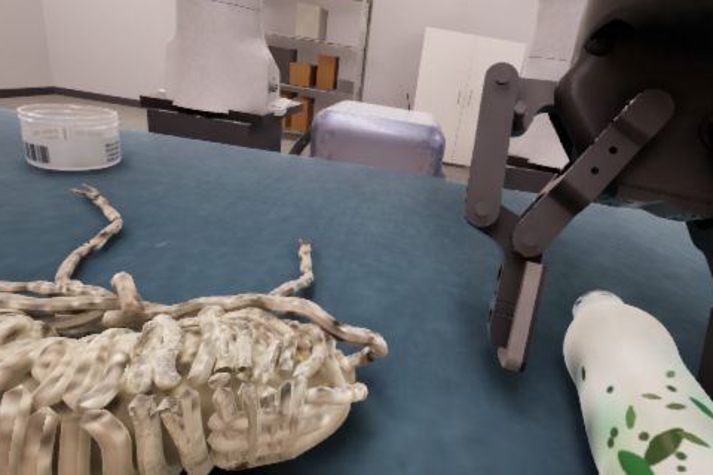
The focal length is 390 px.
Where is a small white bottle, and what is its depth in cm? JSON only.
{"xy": [614, 370], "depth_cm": 12.0}
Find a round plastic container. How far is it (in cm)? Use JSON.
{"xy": [69, 137], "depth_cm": 27.2}
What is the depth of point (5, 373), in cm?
7.9
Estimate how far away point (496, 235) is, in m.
0.139
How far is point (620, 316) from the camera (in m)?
0.140
